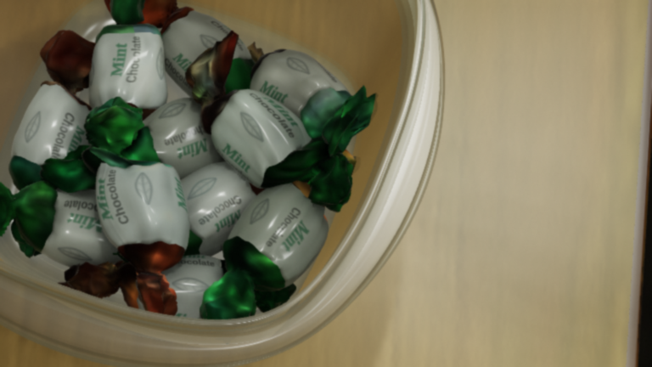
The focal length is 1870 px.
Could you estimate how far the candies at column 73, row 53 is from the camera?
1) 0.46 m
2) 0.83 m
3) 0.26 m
1) 0.46 m

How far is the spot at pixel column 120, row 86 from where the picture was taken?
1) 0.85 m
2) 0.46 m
2) 0.46 m

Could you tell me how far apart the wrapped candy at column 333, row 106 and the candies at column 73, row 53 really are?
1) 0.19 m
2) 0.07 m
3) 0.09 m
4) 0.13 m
2) 0.07 m

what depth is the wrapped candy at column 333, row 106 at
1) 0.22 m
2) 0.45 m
2) 0.45 m

